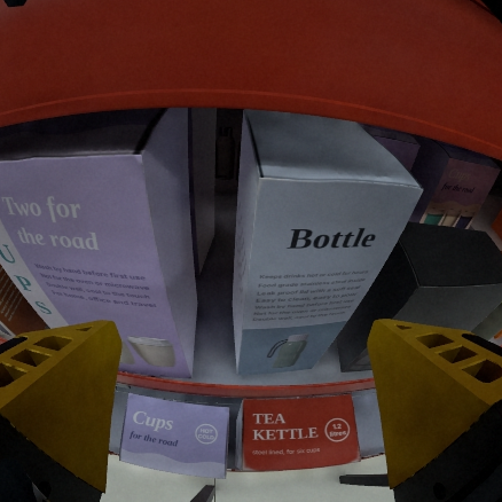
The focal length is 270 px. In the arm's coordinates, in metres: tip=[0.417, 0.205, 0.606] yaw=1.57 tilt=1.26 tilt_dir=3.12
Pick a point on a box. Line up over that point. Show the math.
Box: pixel (314, 205)
Going straight down, the gripper lands at: (230, 440)
Offset right in the image: about 0.031 m
Offset up in the image: about 0.055 m
Image right, in the arm's axes = (cos(yaw), sin(yaw)) = (cos(1.57), sin(1.57)) = (0.001, 1.000)
Image up, in the arm's axes = (-sin(yaw), cos(yaw)) = (-1.000, 0.001)
Move = offset right * image right + offset up * image up = 0.031 * (0.001, 1.000) + 0.055 * (-1.000, 0.001) = (-0.055, 0.031) m
Target = tip + move = (0.417, 0.205) + (-0.055, 0.031) = (0.362, 0.236) m
Distance to move = sqrt((-0.055)^2 + 0.031^2) = 0.063 m
Already lined up (within 0.02 m)? 0.063 >= 0.02, so no
